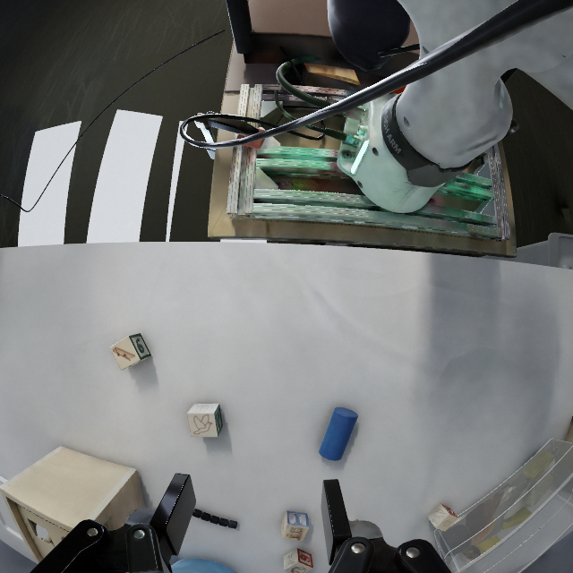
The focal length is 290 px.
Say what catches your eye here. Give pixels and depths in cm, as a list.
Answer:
- blue cylinder block (338, 420): 28.0 cm
- wooden letter block (135, 353): 27.2 cm

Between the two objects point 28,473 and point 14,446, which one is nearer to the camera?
point 28,473

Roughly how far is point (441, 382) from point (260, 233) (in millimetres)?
337

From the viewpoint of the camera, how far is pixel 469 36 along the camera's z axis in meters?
0.04

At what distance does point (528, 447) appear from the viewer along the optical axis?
0.31 metres

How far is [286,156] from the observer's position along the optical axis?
41.5 cm

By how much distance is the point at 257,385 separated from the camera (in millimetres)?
305

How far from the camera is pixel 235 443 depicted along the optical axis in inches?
11.83

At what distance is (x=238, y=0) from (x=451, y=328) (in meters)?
0.57

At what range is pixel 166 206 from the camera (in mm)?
1369

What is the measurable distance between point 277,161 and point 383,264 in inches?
8.86

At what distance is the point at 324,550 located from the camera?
11.63 inches

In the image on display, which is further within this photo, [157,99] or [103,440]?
[157,99]

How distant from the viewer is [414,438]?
307 mm

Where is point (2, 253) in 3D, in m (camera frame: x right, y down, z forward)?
(-0.458, -0.053, 0.298)

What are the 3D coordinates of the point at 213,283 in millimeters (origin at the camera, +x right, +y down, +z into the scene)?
(-80, -3, 308)

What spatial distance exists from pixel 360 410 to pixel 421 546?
0.840 ft

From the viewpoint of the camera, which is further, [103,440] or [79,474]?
[103,440]
